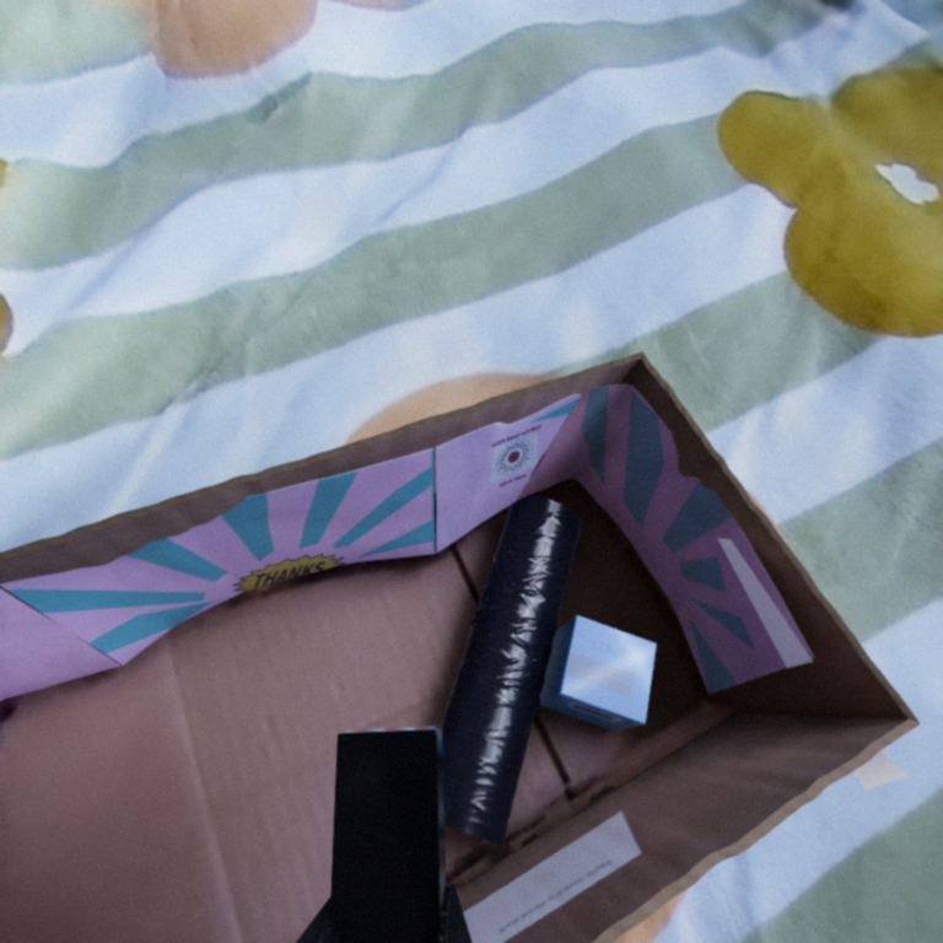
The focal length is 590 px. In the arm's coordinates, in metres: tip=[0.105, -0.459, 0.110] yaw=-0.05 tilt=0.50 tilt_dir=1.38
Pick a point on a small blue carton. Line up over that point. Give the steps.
Small blue carton: pixel (583, 663)
Spot straight below the gripper: (410, 823)
Offset right in the picture ≈ 0.071 m
Offset up in the picture ≈ 0.061 m
Picture right, in the arm's axes = (cos(yaw), sin(yaw)) = (cos(-0.05), sin(-0.05)) = (0.999, -0.050)
Picture up, in the arm's axes = (-sin(yaw), cos(yaw)) = (0.050, 0.999)
Move = offset right × picture right + offset up × picture up = 0.071 × (0.999, -0.050) + 0.061 × (0.050, 0.999) = (0.074, 0.057) m
New position = tip + move = (0.105, -0.459) + (0.074, 0.057) = (0.179, -0.402) m
Length of the move = √(0.074² + 0.057²) = 0.093 m
Lined up already (within 0.02 m)? 0.093 ≥ 0.02, so no
